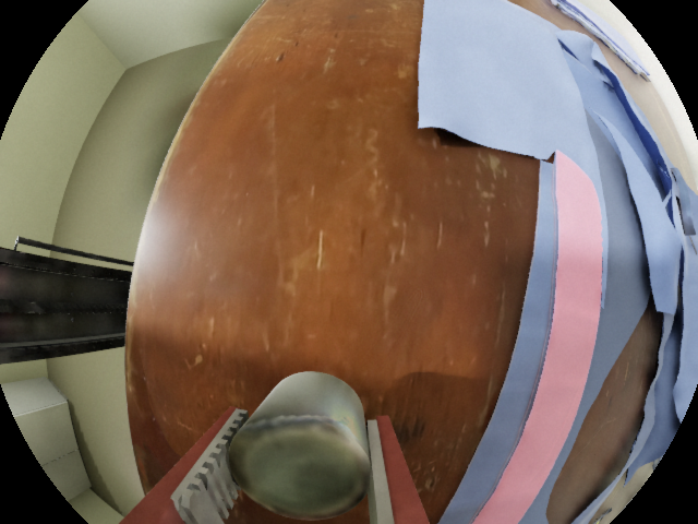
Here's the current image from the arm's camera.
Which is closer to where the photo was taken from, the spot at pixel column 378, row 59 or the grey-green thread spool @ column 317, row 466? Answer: the grey-green thread spool @ column 317, row 466
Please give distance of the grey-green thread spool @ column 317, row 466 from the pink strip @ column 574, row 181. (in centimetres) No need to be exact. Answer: 23 cm
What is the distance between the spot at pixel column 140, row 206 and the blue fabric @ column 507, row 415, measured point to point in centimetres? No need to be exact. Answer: 151 cm
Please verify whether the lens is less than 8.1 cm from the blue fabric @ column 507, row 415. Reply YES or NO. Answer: NO
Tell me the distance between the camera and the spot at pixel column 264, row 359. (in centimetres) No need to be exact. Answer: 12 cm
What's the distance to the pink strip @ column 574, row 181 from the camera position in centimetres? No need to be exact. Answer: 13 cm
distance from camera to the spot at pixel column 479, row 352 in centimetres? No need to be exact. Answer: 12 cm
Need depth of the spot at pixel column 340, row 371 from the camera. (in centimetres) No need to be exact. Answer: 12 cm
